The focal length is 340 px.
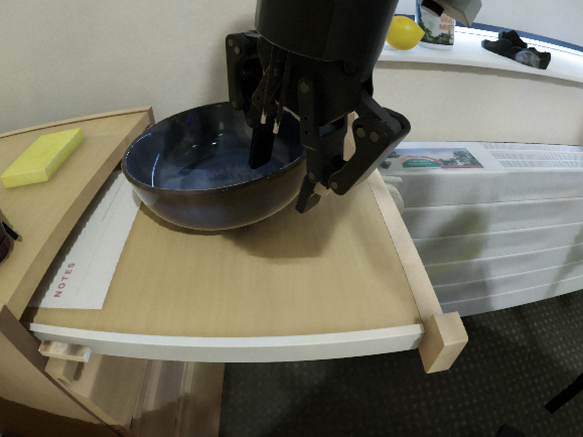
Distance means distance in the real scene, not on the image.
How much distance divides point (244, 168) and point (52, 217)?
200mm

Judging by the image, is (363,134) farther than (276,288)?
No

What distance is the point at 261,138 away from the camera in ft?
0.83

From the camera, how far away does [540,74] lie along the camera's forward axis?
0.52 m

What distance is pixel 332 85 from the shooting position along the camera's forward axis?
0.568ft

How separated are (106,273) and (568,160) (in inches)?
33.63

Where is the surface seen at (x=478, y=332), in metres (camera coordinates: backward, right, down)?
(-0.921, 0.591, 0.361)

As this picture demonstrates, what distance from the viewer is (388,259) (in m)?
0.26

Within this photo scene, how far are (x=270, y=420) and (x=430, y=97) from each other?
0.83 m

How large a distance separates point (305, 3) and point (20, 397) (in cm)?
43.8

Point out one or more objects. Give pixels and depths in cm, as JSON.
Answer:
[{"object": "yellow sponge", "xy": [53, 145], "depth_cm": 33.9}]

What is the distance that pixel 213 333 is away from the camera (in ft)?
0.69

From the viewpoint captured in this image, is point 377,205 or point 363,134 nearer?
point 363,134

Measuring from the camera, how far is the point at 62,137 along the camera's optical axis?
0.36 metres

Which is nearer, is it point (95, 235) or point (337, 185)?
point (337, 185)

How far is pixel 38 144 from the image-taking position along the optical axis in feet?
1.14

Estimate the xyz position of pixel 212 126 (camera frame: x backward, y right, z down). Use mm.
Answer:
(-383, -92, -108)

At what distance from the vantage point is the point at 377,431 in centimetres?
72.2
